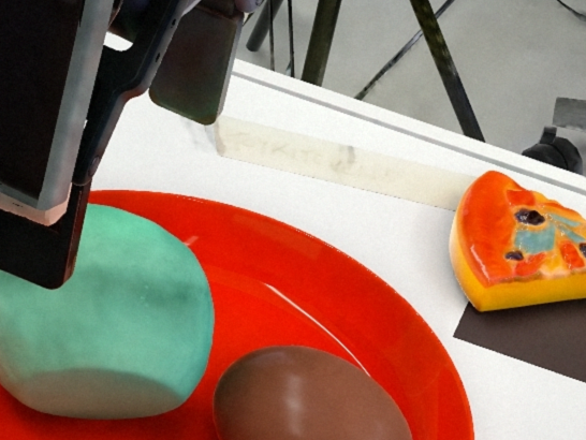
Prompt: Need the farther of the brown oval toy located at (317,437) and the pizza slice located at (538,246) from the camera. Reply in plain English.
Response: That's the pizza slice.

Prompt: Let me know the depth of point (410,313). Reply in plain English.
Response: The camera is 59.6 centimetres from point (410,313).

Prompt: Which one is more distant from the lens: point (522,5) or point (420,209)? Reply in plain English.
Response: Point (522,5).

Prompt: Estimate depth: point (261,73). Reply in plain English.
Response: About 72.0 centimetres.

